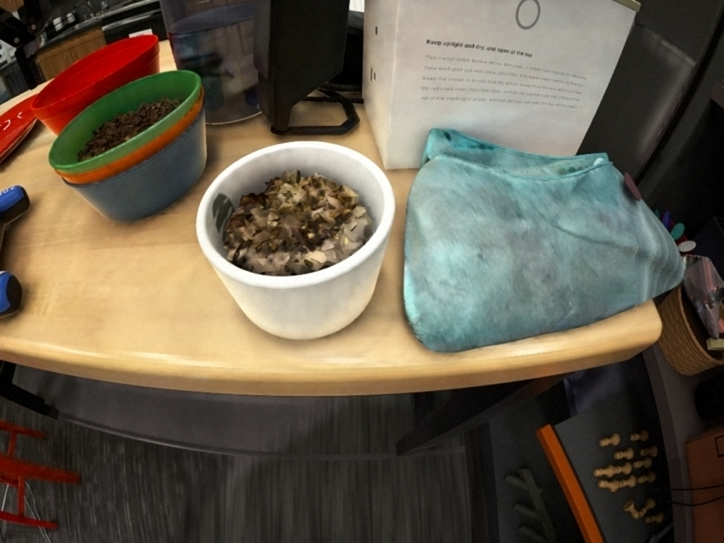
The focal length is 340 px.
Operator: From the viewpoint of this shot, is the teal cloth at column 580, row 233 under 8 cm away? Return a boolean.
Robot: False
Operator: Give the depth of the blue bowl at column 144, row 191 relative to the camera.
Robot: 17.8 cm
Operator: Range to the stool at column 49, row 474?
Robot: 67.6 cm
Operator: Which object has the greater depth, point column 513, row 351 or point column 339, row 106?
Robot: Point column 339, row 106
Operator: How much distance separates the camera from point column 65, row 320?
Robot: 15.3 cm
